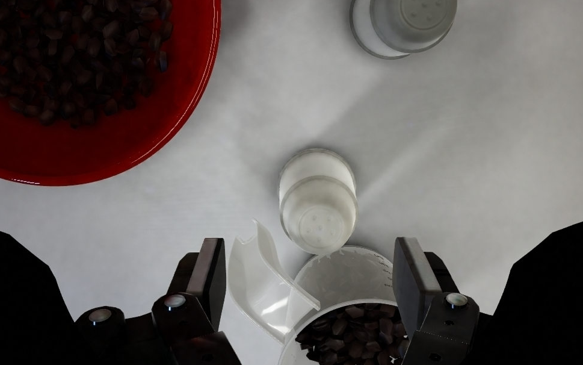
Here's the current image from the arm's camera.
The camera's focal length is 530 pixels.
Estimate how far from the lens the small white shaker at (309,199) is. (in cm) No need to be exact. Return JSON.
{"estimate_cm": 23}
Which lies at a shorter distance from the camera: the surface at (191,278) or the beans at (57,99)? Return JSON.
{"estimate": "surface at (191,278)"}
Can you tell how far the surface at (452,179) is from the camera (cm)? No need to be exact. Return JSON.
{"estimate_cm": 30}
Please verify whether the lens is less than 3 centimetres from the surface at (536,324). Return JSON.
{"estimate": true}
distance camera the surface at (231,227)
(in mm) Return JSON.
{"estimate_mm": 311}
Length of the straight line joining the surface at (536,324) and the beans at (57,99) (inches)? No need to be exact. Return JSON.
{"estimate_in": 12}
